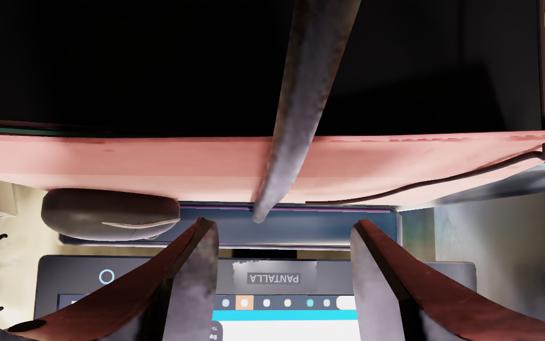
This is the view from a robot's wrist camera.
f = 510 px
**Question:** Would you say point x=230, y=145 sits under 46 centimeters away from the camera?
[A] No
[B] Yes
**Answer:** B

**Question:** Would you say point x=63, y=205 sits under 10 centimeters away from the camera?
[A] Yes
[B] No
**Answer:** B

**Question:** Would you say point x=84, y=170 sits under 10 centimeters away from the camera?
[A] No
[B] Yes
**Answer:** A

**Question:** Would you say the dark grey mouse at pixel x=126, y=220 sits under 23 centimeters away from the camera?
[A] No
[B] Yes
**Answer:** A

**Question:** Would you say the long dark bar at pixel x=324, y=39 sits under 23 centimeters away from the camera?
[A] No
[B] Yes
**Answer:** B

**Question:** Would you say point x=126, y=59 sits under 10 centimeters away from the camera?
[A] No
[B] Yes
**Answer:** A

